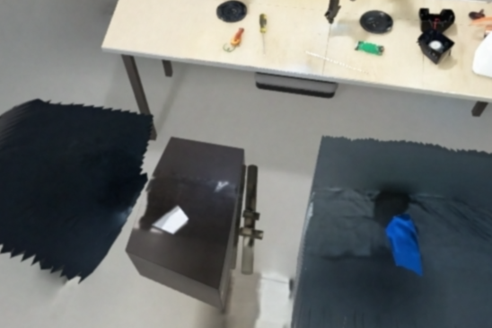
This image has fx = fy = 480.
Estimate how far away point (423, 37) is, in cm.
203.7
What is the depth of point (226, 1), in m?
2.293
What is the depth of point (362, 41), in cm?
210.3
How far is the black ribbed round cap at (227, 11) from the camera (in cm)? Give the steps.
Real span ≈ 14.3 cm
Edge pixels: (216, 11), (246, 11)
Span in pixels = 246 - 216 = 30 px
Distance = focal length * real span / span in pixels = 480 * 14.3 / 30 = 228.8 cm
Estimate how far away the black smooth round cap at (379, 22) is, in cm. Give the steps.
Real span ≈ 15.0 cm
Edge pixels: (359, 22), (393, 22)
Span in pixels = 393 - 359 = 34 px
Distance = focal length * real span / span in pixels = 480 * 15.0 / 34 = 211.8 cm
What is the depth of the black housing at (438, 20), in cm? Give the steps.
Real span ≈ 15.7 cm
Edge pixels: (418, 20), (454, 21)
Span in pixels = sqrt((454 - 418)^2 + (21 - 20)^2) = 36 px
Distance = focal length * real span / span in pixels = 480 * 15.7 / 36 = 209.3 cm
